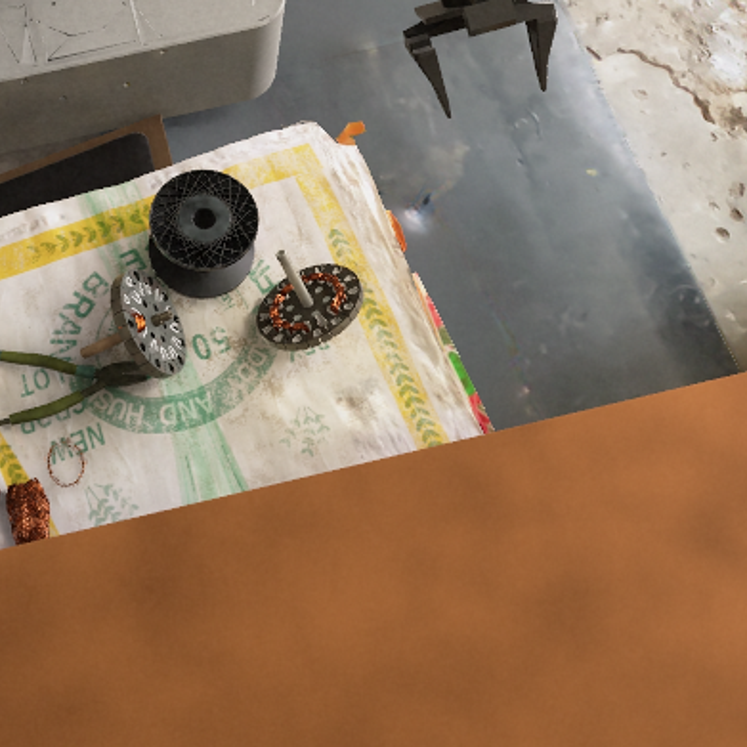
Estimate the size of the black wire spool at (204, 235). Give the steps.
Actual size ≈ 14.6 cm
Endpoints: (204, 170), (204, 299)
Size in pixels = 299 − 170 = 129 px
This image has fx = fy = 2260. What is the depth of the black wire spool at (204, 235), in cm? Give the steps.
Depth = focal length × actual size ÷ size in pixels = 2260 × 14.6 ÷ 129 = 255.8 cm
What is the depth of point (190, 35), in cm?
273.3
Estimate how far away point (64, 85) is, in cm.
275.2
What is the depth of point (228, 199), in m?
2.504
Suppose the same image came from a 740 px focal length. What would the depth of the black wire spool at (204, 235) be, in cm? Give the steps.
Depth = focal length × actual size ÷ size in pixels = 740 × 14.6 ÷ 129 = 83.8 cm
